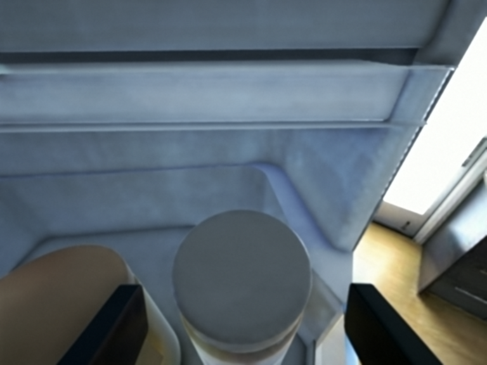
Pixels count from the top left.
The lateral shift required before the jaws line up with the spot at 337,268 is 5.8 centimetres to the right.
In the gripper's forward direction, the gap from the tips to the spot at 337,268 measures 4.1 centimetres.
The left/right displacement of the spot at 24,206 relative to the tool tip is 25.3 centimetres to the left.
The horizontal offset in the image from the tool tip to the spot at 226,205 is 2.3 centimetres to the left.
